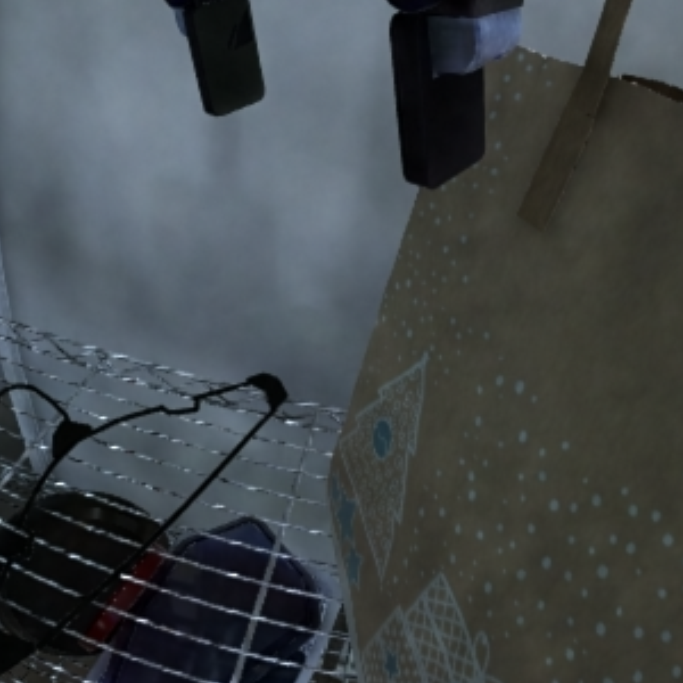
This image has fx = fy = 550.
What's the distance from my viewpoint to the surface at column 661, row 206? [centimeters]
~17.0 cm
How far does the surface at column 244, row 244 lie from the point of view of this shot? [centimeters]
~66.0 cm
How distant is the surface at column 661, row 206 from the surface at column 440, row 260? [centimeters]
~12.9 cm
